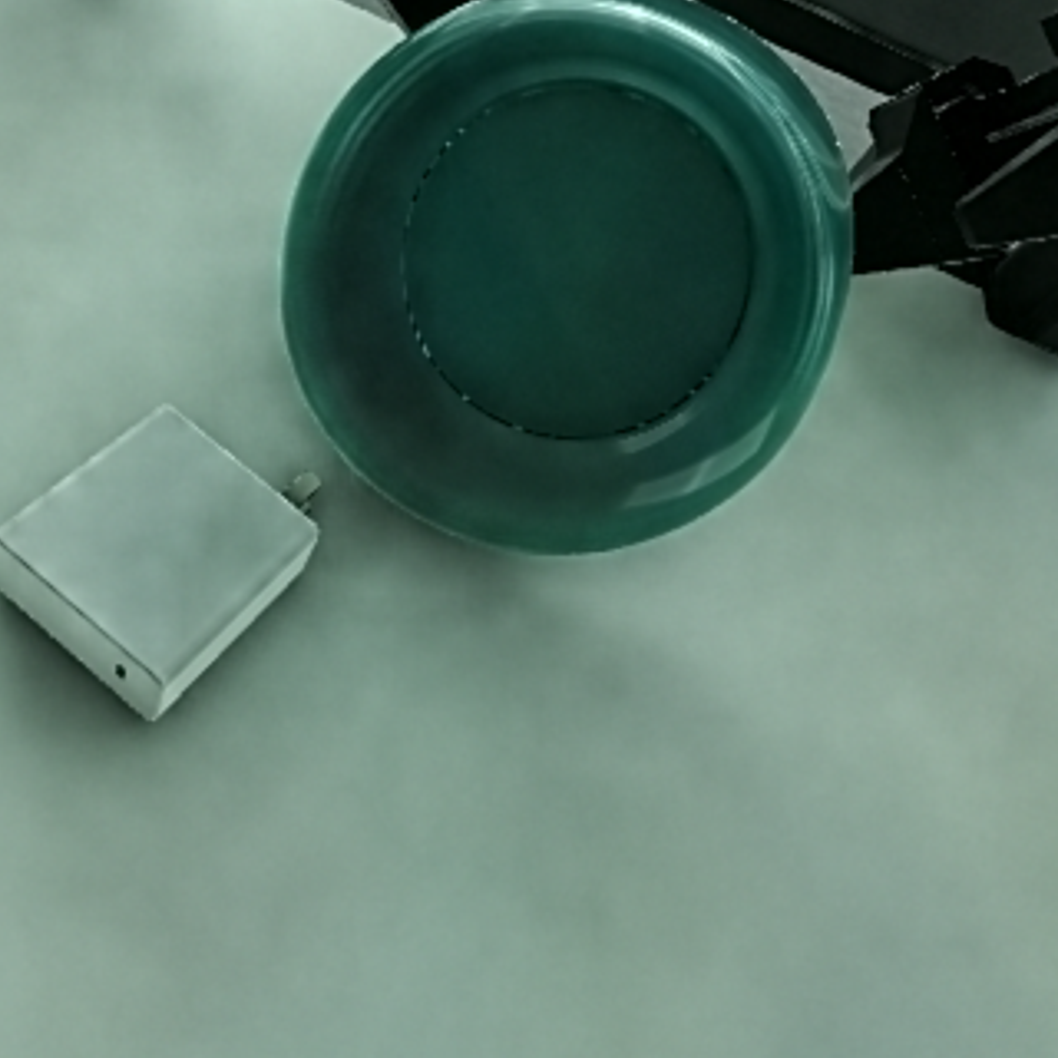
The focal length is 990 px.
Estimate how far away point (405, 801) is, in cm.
26.0
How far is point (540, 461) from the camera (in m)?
0.291
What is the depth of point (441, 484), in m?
0.298
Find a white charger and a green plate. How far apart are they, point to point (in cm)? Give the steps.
White charger: at (153, 596), depth ≈ 24.4 cm
Green plate: at (553, 246), depth ≈ 28.7 cm
Gap across the image ≈ 14.2 cm
Depth gap = 28.7 - 24.4 = 4.3 cm
Total distance = sqrt(gap across the image^2 + depth gap^2) = sqrt(14.2^2 + 4.3^2) = 14.8 cm
